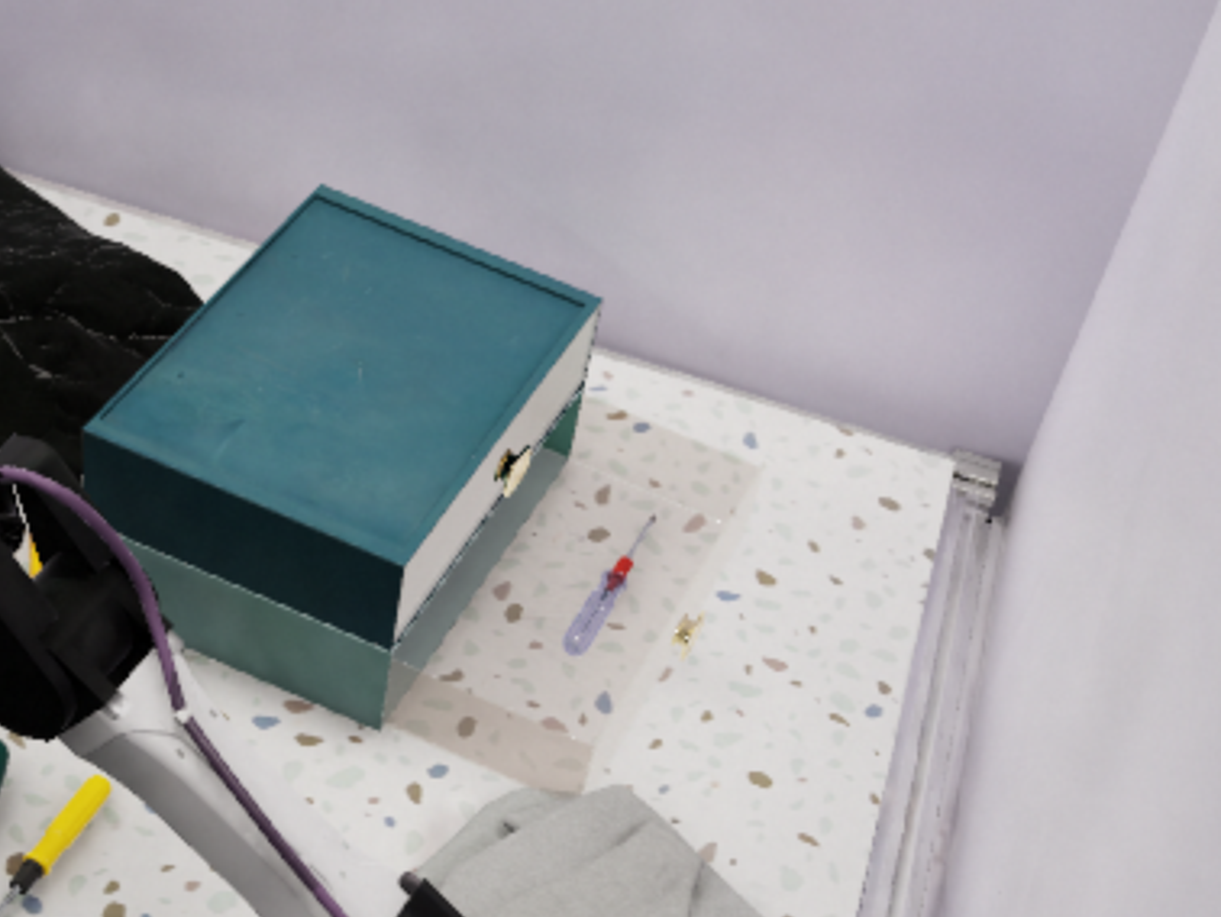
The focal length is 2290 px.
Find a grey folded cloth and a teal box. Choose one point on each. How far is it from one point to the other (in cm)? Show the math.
Grey folded cloth: pixel (583, 899), depth ≈ 145.1 cm
Teal box: pixel (431, 447), depth ≈ 152.2 cm
Gap across the image ≈ 31.2 cm
Depth gap = 152.2 − 145.1 = 7.1 cm
Straight-line distance = √(gap across the image² + depth gap²) = √(31.2² + 7.1²) = 32.0 cm
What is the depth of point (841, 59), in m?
1.682
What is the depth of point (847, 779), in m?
1.614
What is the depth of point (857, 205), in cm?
176.4
